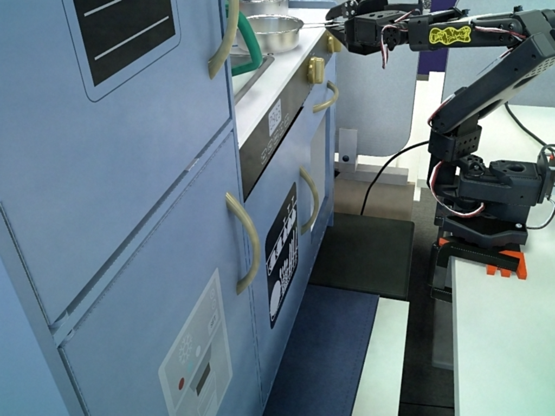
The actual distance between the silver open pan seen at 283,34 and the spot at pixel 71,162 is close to 493 mm.
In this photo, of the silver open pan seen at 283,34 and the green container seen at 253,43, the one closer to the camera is the green container.
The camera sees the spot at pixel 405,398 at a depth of 1619 mm.
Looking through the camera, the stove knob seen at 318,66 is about 744 mm away.
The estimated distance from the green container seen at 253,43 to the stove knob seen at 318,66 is 189 mm.
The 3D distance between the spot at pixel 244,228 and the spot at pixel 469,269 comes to 246 mm.
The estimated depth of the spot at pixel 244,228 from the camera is 539 mm.
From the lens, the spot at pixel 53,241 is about 253 mm away.
